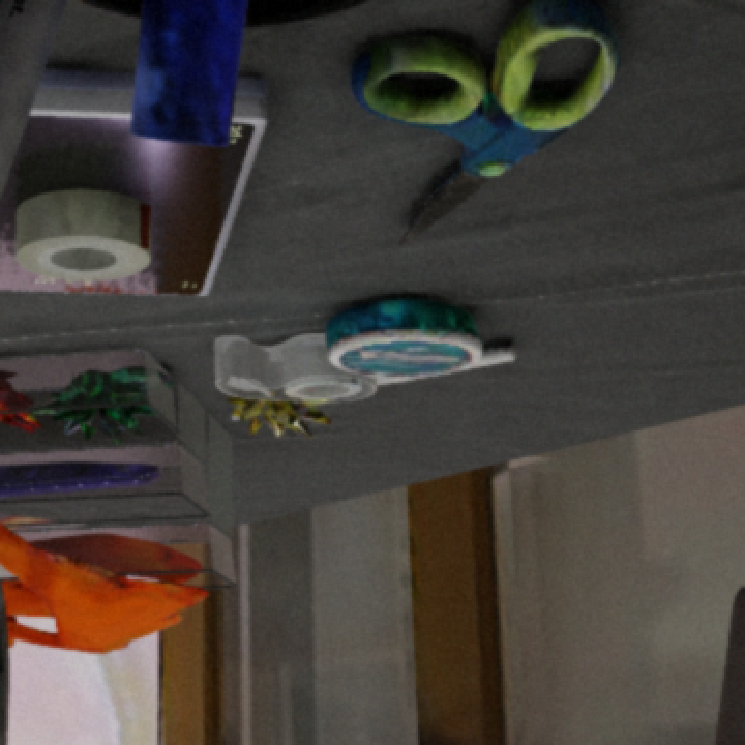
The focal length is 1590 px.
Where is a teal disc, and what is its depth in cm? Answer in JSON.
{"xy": [448, 344], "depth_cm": 78.3}
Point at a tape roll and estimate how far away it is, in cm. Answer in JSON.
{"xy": [56, 234], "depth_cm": 59.5}
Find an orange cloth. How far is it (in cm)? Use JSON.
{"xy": [108, 626], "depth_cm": 100.2}
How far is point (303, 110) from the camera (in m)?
0.573
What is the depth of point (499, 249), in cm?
71.3
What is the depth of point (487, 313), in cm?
80.4
